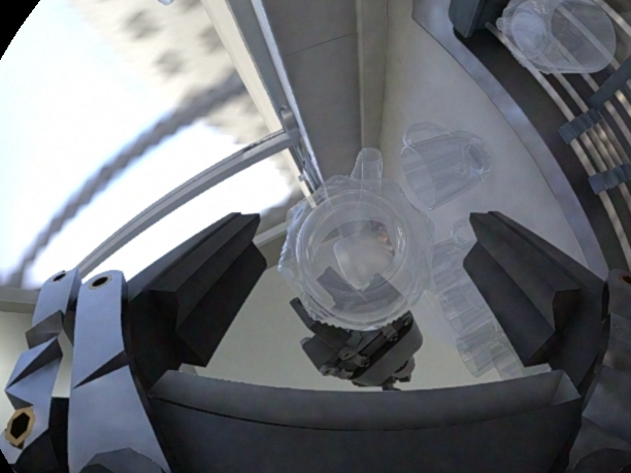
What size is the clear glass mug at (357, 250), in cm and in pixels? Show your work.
Physical size ≈ 6.2 cm
Edges: (314, 192), (404, 313)
Size in the image = √((404 - 314)² + (313 - 192)²) = 151 px
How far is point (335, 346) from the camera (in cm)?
19.0
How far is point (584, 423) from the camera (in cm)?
1.6
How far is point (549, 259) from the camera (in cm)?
5.7
